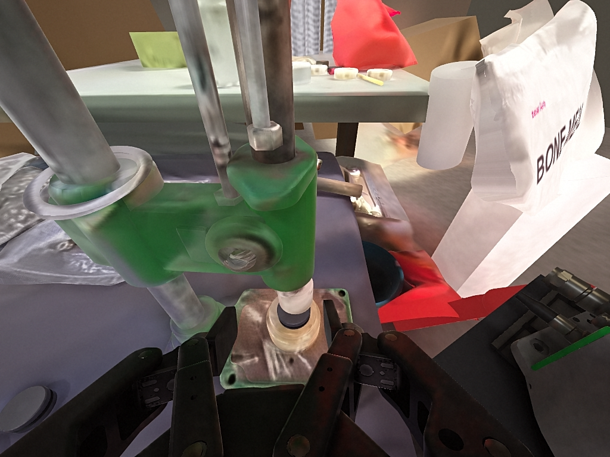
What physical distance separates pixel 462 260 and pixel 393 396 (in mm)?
808

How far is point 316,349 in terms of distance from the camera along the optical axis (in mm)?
245

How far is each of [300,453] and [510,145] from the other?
0.448 m

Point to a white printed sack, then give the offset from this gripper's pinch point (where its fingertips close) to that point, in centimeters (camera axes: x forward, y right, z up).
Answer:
(522, 182), offset (18.8, 34.8, 12.9)

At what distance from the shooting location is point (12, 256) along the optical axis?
1.132ft

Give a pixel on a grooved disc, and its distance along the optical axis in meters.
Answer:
(13, 418), 0.202 meters

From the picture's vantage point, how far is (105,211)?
0.407ft

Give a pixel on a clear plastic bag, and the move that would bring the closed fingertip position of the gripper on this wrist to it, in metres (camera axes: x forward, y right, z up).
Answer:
[22, 160], offset (0.381, -0.653, 0.221)

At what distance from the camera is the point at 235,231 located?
12.6cm

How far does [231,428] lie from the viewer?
68 millimetres

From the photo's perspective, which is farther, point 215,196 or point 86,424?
point 215,196

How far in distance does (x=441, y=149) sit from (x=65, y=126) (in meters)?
0.541

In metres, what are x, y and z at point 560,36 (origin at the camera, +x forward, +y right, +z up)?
(0.414, 0.465, 0.350)

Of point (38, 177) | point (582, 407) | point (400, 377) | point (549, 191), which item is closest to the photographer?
point (400, 377)

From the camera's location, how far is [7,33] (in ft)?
0.280

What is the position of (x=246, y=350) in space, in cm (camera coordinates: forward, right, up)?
(24.6, -6.3, -13.1)

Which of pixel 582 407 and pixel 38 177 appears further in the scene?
pixel 582 407

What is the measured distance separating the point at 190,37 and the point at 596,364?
316mm

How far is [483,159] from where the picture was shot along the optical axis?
1.194 feet

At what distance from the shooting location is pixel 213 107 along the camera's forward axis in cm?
10.1
